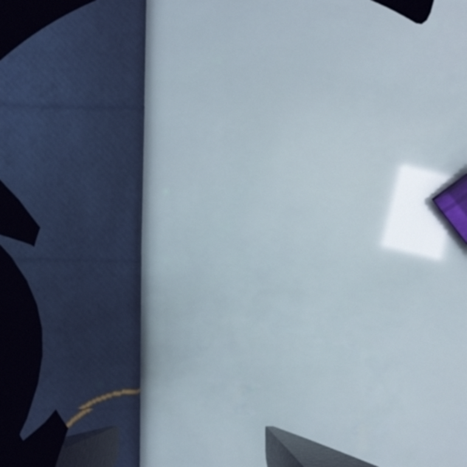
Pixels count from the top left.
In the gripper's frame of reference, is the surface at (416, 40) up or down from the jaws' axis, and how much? 18.5 cm up
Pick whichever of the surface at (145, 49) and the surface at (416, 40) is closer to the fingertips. surface at (145, 49)
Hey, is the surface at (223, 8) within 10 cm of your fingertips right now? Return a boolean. False
